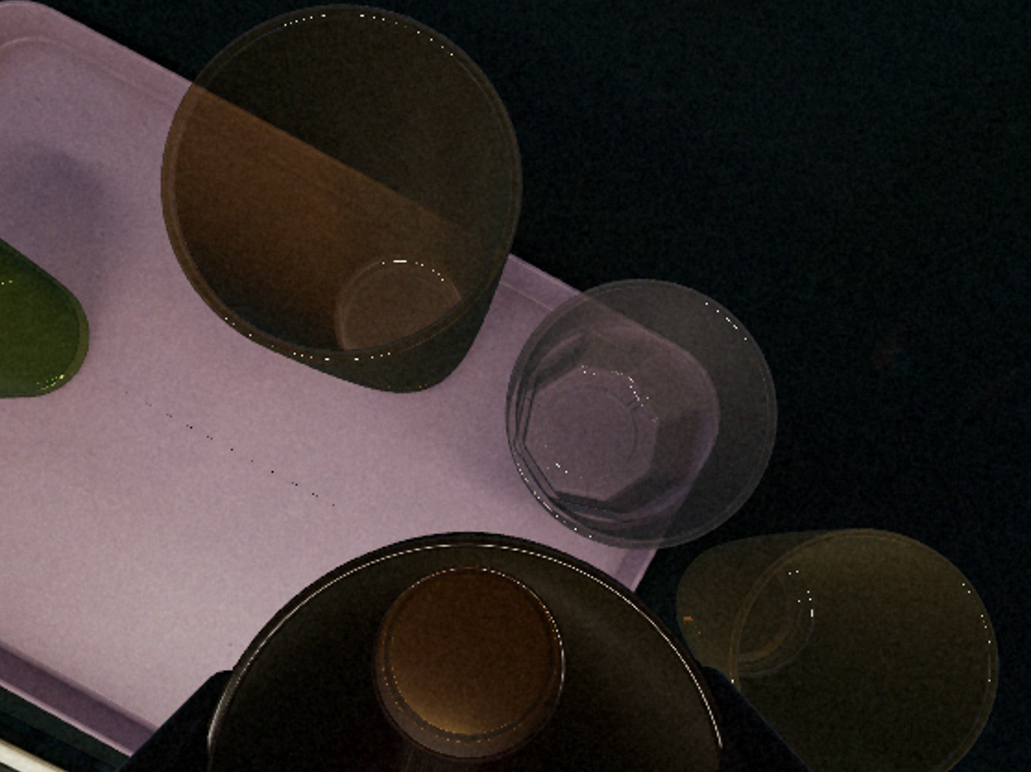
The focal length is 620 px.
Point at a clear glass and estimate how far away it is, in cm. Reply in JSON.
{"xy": [610, 444], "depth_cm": 27.3}
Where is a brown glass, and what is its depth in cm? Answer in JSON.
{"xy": [370, 761], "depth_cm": 13.7}
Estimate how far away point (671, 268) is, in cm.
28.5
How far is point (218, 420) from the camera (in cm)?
28.1
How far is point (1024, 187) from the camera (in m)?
0.286
